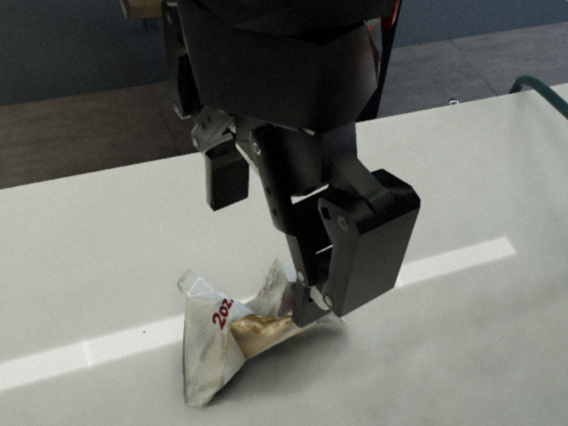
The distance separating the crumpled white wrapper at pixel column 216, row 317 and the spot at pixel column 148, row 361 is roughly 5.4 cm.
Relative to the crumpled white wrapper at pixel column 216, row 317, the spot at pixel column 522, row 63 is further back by 174.5 cm.
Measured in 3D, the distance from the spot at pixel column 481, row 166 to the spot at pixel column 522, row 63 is 175.3 cm.
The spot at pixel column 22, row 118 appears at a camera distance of 177.8 cm.
